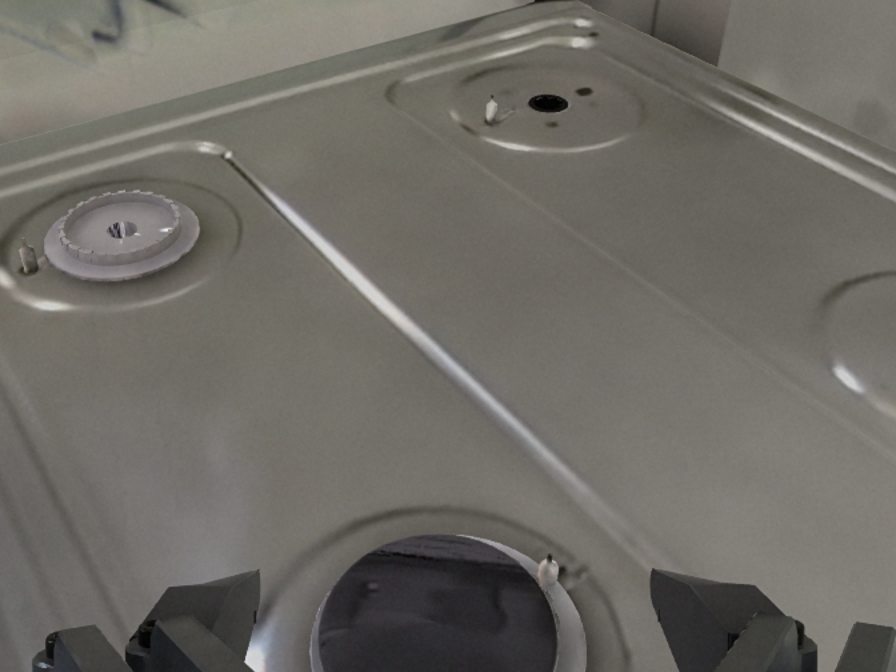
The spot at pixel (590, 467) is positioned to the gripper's right.
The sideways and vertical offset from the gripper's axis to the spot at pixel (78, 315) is 0.152 metres to the left and 0.050 metres up.
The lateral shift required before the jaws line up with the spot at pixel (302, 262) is 0.058 metres to the left.
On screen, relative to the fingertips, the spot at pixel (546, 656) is lower.
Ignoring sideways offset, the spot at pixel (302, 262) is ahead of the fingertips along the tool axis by 0.244 metres.
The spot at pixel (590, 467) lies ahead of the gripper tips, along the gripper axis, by 0.132 metres.
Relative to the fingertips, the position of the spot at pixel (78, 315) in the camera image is higher.
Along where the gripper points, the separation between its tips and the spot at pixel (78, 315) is 0.213 metres.
